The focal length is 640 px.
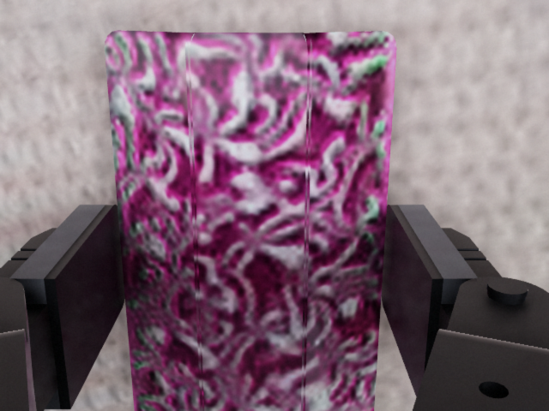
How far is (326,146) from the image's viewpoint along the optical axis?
0.113 m

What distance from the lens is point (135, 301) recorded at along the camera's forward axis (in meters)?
0.129

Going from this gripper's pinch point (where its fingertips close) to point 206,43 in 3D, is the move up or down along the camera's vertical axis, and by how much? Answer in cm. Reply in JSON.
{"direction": "up", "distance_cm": 3.7}

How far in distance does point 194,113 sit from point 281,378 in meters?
0.056

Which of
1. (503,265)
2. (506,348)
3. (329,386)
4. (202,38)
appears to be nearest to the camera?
(506,348)

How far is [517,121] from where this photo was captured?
0.146m

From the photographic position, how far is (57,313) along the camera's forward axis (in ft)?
0.302

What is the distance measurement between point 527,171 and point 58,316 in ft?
0.363

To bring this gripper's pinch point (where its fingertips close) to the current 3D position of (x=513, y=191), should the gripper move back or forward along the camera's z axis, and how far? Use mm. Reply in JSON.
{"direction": "forward", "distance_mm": 26}

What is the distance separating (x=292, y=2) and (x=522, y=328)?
8.9 cm

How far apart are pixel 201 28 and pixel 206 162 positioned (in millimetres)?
41

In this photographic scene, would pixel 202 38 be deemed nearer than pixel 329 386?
Yes

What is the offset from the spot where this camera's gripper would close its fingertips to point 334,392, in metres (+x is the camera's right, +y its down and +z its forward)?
(0.017, 0.029, 0.006)

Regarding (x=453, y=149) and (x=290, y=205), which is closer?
(x=290, y=205)

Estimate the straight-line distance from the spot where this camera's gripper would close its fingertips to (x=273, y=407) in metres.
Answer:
0.032

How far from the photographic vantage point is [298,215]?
11.6cm

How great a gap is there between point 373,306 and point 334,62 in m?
0.051

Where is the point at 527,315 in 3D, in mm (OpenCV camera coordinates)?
(31, 14, 78)

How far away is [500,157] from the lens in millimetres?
149

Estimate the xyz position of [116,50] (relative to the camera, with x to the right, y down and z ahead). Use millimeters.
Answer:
(-28, -27, 112)

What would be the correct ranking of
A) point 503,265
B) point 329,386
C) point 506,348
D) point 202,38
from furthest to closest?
point 503,265 > point 329,386 > point 202,38 > point 506,348

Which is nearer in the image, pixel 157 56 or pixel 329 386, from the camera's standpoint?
pixel 157 56

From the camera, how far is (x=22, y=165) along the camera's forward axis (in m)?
0.148

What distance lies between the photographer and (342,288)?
0.124 m

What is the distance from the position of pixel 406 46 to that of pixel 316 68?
0.041m

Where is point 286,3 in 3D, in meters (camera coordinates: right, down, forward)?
(0.002, -0.044, 0.137)

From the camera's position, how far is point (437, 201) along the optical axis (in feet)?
0.500
